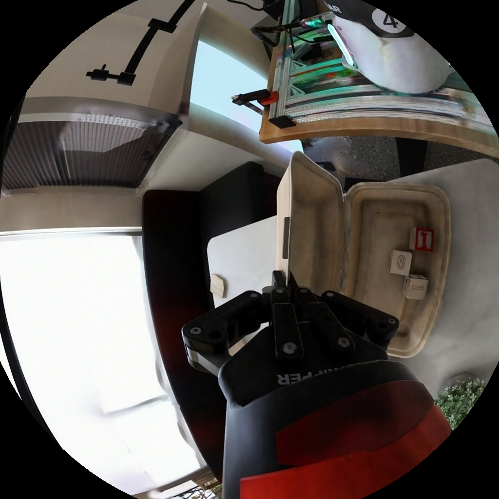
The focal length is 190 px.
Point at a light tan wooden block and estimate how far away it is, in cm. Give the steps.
Pixel: (216, 282)
Opposite edges: (218, 274), (218, 296)
Span in the image = 296 - 274 = 22 px
Physical span ≈ 6.8 cm
Depth = focal length * physical span / span in the image = 190 * 6.8 / 22 = 58.7 cm
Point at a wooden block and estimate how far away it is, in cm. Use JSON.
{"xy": [405, 259], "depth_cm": 19.0}
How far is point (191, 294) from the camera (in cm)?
104.3
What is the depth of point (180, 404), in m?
0.902
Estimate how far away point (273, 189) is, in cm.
97.4
